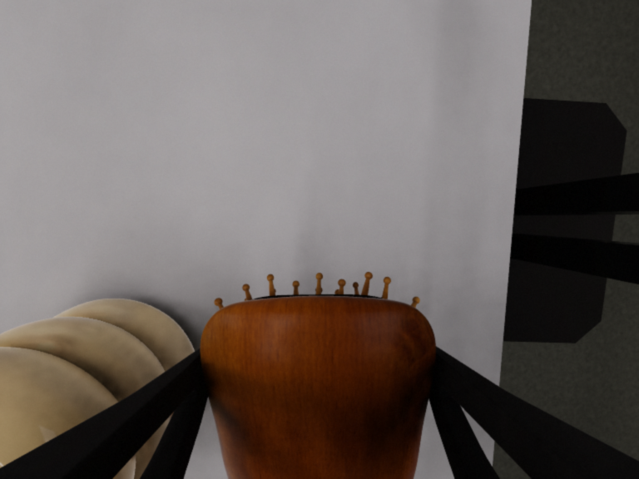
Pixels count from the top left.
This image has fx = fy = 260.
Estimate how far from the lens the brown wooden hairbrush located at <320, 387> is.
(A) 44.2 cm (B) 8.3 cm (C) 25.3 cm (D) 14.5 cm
B
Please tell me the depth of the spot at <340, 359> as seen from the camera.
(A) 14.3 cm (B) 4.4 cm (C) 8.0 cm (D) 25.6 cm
C
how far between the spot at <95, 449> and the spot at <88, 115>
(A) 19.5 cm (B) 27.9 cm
A
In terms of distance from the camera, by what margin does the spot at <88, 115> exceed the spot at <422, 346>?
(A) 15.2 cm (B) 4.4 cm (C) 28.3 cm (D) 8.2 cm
D
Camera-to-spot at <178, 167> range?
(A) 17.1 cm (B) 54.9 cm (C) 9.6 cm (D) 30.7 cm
A
